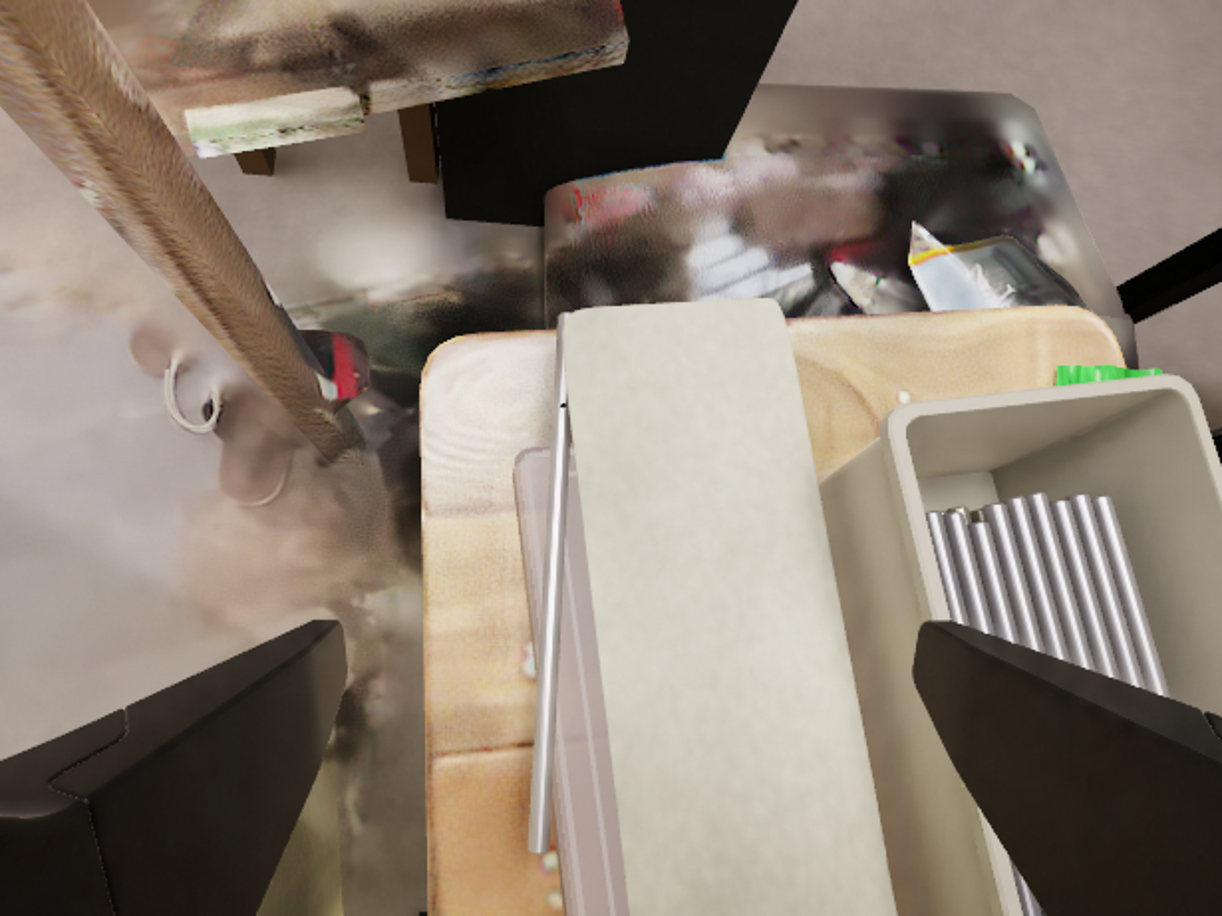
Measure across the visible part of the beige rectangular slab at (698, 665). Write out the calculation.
Actual span: about 9.3 cm
Opposite edges: (602, 678), (848, 647)
Apparent span = sqrt((848 - 602)^2 + (678 - 647)^2) = 248 px
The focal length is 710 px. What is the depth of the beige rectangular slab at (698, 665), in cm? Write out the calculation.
Distance = focal length * actual span / apparent span = 710 * 9.3 / 248 = 26.6 cm
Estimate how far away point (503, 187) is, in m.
1.038
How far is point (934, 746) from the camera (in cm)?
23.3
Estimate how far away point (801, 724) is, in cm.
25.6
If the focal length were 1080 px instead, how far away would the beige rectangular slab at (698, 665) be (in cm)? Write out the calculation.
Distance = focal length * actual span / apparent span = 1080 * 9.3 / 248 = 40.5 cm
